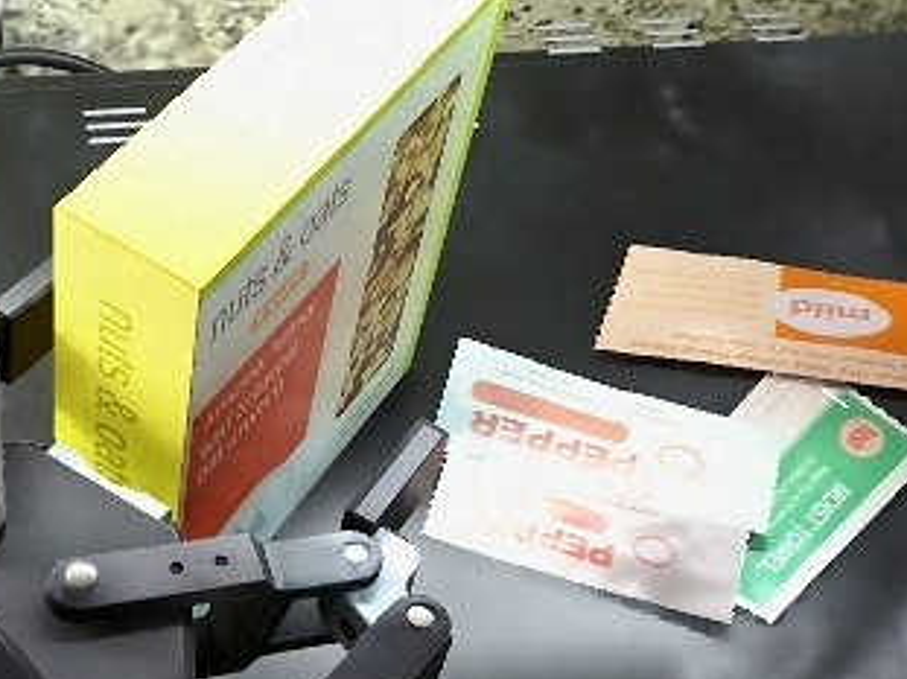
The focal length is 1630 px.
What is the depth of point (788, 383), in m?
0.541
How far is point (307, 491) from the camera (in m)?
0.489
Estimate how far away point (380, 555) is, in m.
0.330
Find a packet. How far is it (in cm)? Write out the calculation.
Pixel: (520, 389)
Edge pixels: (443, 391), (772, 487)
Size in the image = sqrt((772 - 443)^2 + (487 - 391)^2) = 343 px
Physical size: about 10.6 cm
Depth = focal length * physical size / size in the image = 1630 * 10.6 / 343 = 50.4 cm
